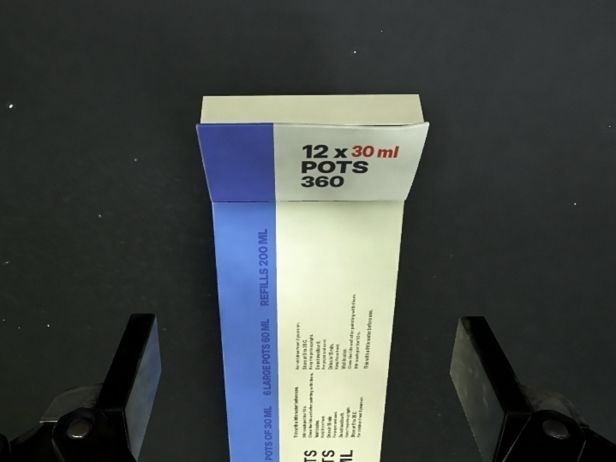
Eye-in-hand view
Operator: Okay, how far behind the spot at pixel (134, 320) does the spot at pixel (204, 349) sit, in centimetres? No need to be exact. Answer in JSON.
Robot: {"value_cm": 14}
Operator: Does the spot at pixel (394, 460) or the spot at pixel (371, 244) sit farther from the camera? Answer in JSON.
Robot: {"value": "spot at pixel (394, 460)"}
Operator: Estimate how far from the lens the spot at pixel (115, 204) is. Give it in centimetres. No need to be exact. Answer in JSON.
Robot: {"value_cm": 25}
